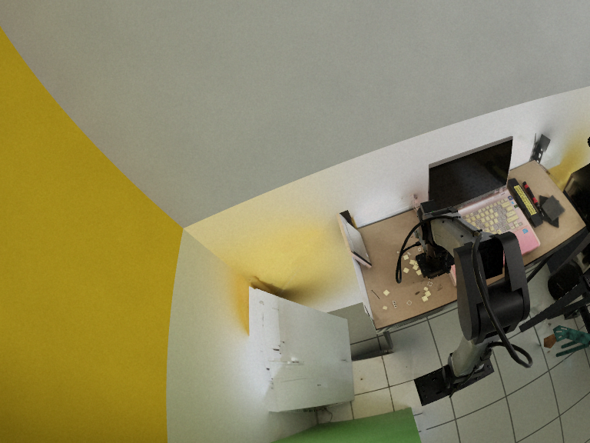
So how far away from us is the long black box @ (528,211) in this picture?
Answer:
0.593 metres from the camera.
Give me the depth of the white rectangular slab @ (306,333).
Answer:
Roughly 1.163 metres.
How far is the surface at (317,317) from me, looking through this camera?
Answer:
It's roughly 1.269 metres from the lens.
Depth estimate for the surface at (488,163), please.
Answer:
The camera is 0.588 metres from the surface at (488,163).
Is it the surface at (322,392) or the surface at (522,272) that's closer to the camera?
Answer:
Going with the surface at (522,272).
I'd like the distance from the camera to the surface at (336,318).
Answer:
About 1.362 metres.
Camera distance of the surface at (521,304)?
Answer:
It's 0.216 metres away.
The long black box @ (528,211) is how far from the white rectangular slab @ (306,333)?
Answer:
roughly 1.088 metres
